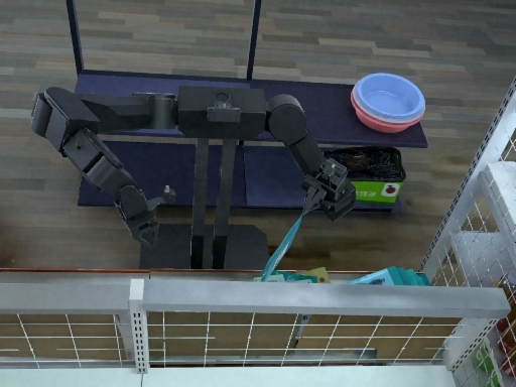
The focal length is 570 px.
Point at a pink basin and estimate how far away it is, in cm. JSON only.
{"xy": [363, 116], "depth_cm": 284.9}
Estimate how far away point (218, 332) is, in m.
1.531
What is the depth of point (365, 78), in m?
2.970
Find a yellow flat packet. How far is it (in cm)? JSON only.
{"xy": [323, 279], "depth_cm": 179.7}
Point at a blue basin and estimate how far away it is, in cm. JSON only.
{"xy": [386, 96], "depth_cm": 303.9}
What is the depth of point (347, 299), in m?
1.371
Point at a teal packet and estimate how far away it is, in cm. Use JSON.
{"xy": [271, 263], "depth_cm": 150.9}
